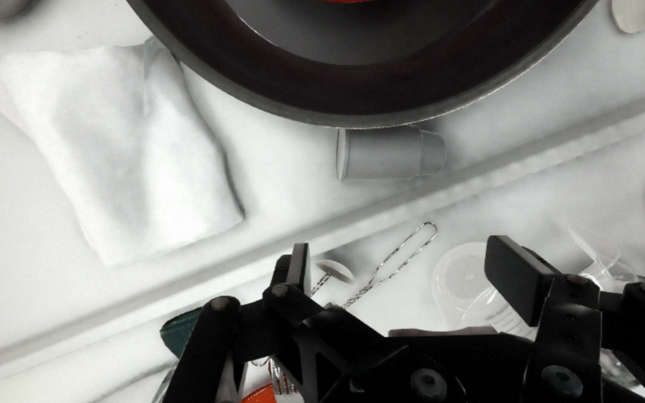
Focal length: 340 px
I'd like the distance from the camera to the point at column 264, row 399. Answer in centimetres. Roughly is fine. 29 centimetres.
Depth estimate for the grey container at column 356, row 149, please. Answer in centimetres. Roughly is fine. 22 centimetres.
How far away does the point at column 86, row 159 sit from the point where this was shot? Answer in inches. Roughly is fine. 8 inches.
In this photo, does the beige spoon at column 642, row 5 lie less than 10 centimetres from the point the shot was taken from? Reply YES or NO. NO.
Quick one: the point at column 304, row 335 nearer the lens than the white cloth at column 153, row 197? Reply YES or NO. YES.
